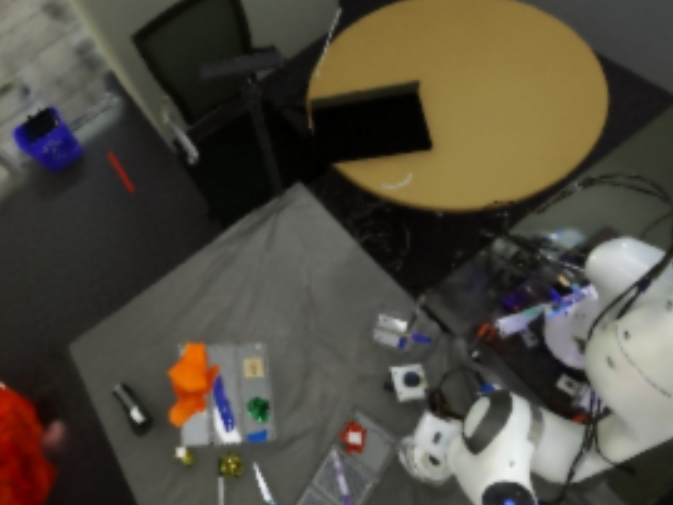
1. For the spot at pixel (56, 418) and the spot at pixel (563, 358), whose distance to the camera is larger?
the spot at pixel (56, 418)
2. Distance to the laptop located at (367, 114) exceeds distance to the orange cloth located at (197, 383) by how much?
0.44 m
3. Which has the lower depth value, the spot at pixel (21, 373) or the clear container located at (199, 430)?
the clear container located at (199, 430)
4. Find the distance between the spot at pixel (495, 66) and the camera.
1.63 m
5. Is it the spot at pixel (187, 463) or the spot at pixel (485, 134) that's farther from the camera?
the spot at pixel (485, 134)
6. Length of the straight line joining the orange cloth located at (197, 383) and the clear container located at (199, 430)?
0.12 m
